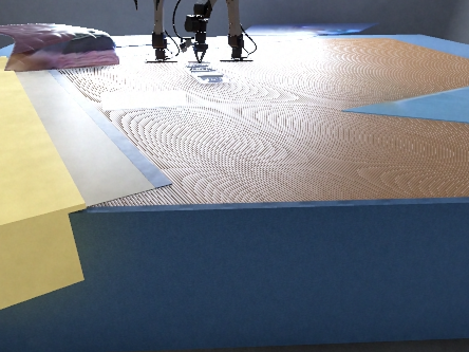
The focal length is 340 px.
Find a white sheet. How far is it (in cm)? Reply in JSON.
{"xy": [147, 103], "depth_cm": 135.8}
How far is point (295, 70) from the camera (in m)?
1.850
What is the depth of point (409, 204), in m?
0.744
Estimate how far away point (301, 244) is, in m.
0.797
